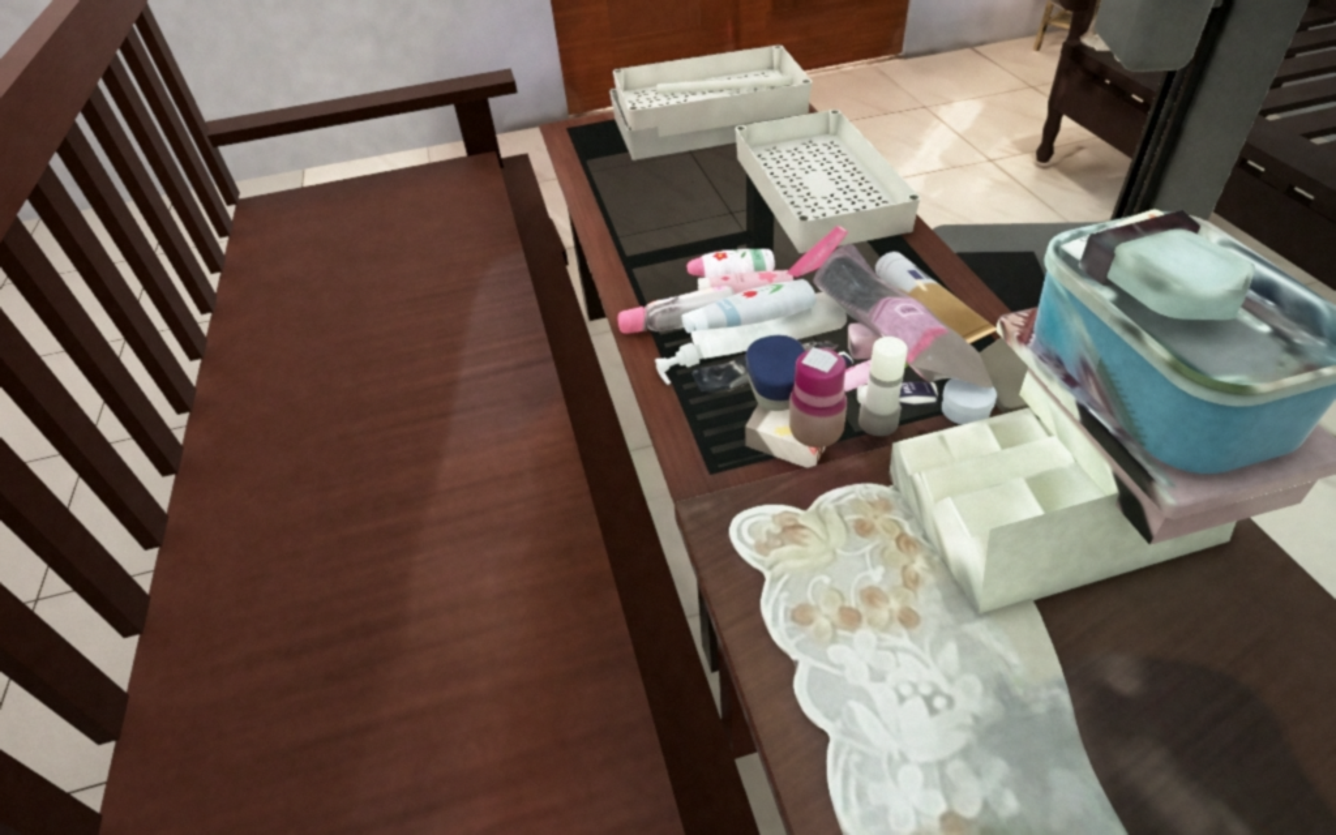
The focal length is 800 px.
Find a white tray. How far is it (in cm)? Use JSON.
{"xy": [689, 141], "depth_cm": 142.5}
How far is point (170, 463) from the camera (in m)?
1.059
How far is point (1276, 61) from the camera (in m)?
1.144
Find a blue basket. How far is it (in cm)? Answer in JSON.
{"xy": [1157, 307], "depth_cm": 61.7}
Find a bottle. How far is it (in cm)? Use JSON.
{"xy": [805, 416], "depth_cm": 83.3}
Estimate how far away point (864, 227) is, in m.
1.175
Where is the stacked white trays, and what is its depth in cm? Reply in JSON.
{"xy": [716, 65], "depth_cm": 152.1}
